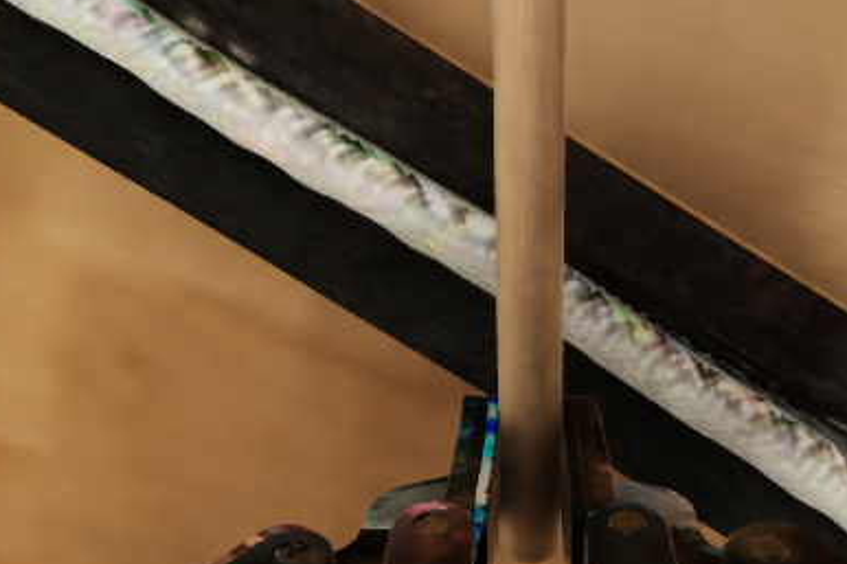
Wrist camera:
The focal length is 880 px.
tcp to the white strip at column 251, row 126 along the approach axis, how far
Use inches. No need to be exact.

2 in

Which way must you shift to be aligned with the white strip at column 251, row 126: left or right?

Left

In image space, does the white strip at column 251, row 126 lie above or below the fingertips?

Above

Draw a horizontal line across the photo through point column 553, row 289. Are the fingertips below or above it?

Below

